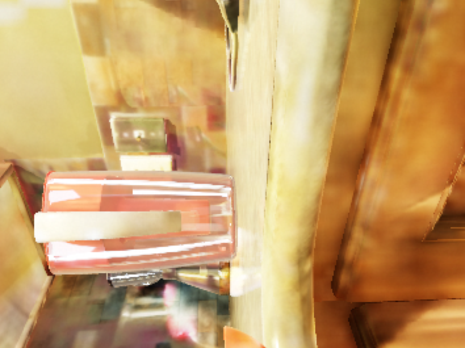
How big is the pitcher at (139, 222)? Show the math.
True size ≈ 23.2 cm
Opposite edges: (34, 222), (237, 222)
Size in the image = 237 − 34 = 203 px
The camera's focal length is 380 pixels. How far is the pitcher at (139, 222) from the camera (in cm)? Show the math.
Depth = focal length × true size ÷ size in the image = 380 × 23.2 ÷ 203 = 43.4 cm
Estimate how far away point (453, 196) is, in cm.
23.8
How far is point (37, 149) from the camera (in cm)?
88.7
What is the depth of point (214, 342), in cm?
94.7
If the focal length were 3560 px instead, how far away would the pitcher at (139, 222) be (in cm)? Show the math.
Depth = focal length × true size ÷ size in the image = 3560 × 23.2 ÷ 203 = 406.9 cm
